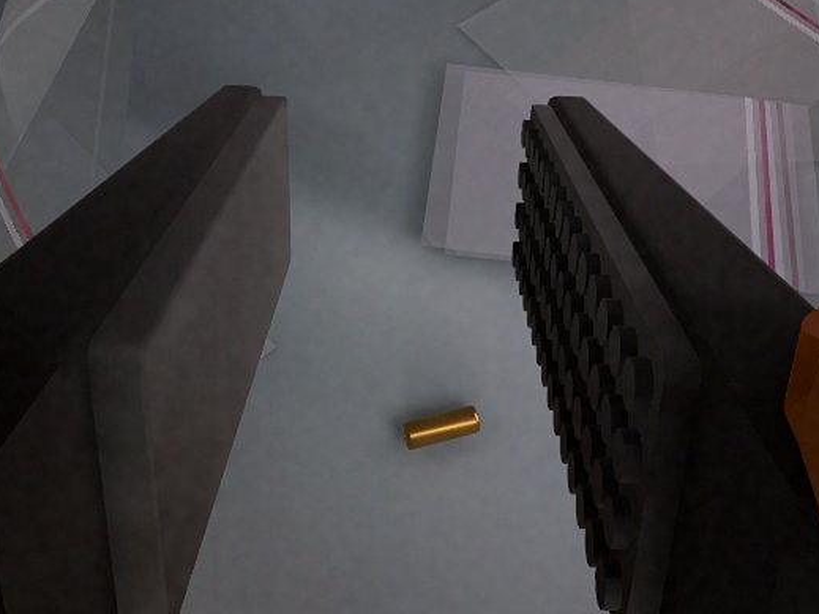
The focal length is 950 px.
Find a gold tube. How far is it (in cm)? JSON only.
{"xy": [452, 423], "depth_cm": 24.2}
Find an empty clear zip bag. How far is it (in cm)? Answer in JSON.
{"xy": [652, 44], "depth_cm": 31.0}
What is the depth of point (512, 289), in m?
0.270
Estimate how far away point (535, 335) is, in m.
0.092
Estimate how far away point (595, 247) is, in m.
0.069
